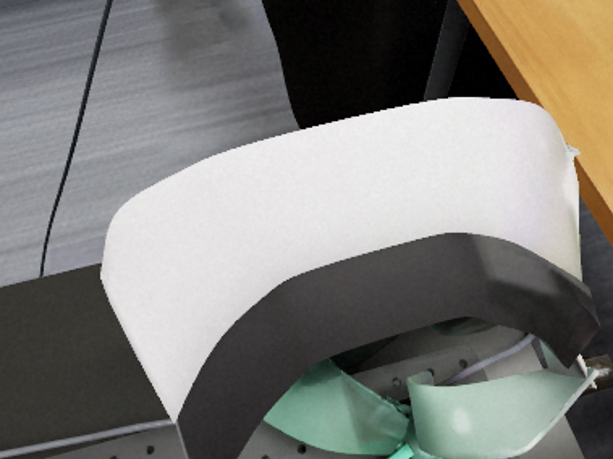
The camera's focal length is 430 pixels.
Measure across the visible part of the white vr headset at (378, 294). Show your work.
Physical size ≈ 16.0 cm
Edge pixels: (127, 338), (580, 260)
Size in pixels = √((580 − 127)² + (338 − 260)²) = 460 px
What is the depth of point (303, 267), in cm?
13.5
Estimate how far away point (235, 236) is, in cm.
13.1
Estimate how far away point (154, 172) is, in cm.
142.6
